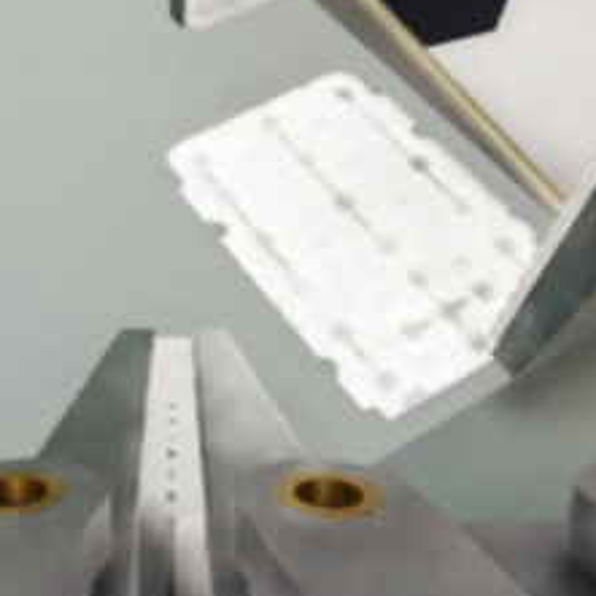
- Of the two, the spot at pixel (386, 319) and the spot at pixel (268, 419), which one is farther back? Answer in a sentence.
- It would be the spot at pixel (386, 319).
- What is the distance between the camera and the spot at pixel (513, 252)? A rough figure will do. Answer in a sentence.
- That's 15 centimetres.
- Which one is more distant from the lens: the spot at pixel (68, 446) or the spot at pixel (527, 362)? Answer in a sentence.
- The spot at pixel (527, 362) is the more distant one.
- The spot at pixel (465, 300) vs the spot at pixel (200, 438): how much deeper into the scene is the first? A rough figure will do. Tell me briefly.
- 8 centimetres behind.
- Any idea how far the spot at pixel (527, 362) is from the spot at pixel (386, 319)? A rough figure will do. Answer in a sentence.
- I'd say 3 centimetres.
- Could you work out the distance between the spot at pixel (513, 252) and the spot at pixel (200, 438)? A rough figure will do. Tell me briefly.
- Roughly 10 centimetres.
